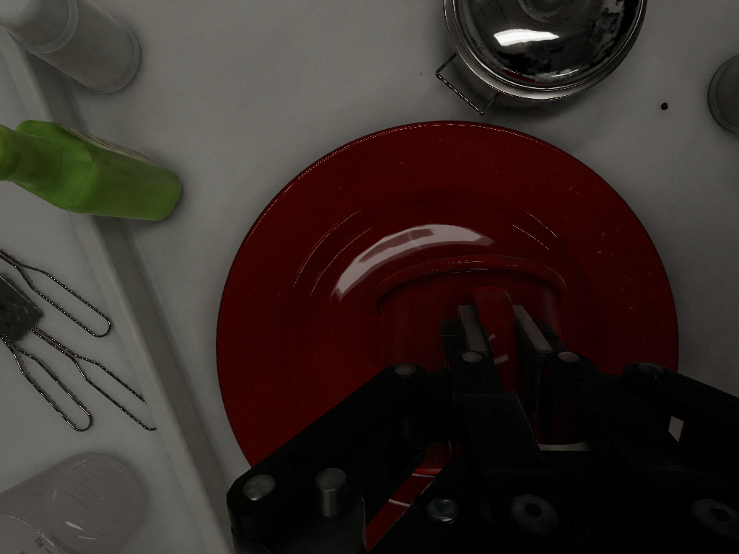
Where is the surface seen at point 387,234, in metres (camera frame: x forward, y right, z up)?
(0.276, 0.011, 0.026)

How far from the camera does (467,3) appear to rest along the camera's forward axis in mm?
224

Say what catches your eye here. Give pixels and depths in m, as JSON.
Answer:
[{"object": "green bottle", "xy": [47, 167], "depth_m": 0.187}, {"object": "steel pot", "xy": [484, 89], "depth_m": 0.254}, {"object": "slotted turner", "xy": [29, 322], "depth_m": 0.295}]

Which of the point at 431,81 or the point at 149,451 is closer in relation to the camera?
the point at 431,81

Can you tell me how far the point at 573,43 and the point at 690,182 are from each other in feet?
0.381

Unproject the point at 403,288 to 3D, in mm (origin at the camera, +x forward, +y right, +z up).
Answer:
(200, 15, -5)

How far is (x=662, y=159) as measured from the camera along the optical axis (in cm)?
26.8

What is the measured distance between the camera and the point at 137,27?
0.275 meters

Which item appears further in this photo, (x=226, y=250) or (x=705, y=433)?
(x=226, y=250)

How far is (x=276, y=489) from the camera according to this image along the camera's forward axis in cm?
8.3

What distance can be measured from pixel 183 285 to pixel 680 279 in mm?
298

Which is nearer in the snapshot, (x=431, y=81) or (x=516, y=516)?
(x=516, y=516)

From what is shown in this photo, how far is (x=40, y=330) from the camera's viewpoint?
0.296m

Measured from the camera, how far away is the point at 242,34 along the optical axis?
27.3 centimetres

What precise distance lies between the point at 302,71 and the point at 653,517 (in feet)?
0.885

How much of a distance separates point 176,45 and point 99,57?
4.5 cm

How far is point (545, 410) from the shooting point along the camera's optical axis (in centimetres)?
12.4

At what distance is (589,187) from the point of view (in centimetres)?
25.0
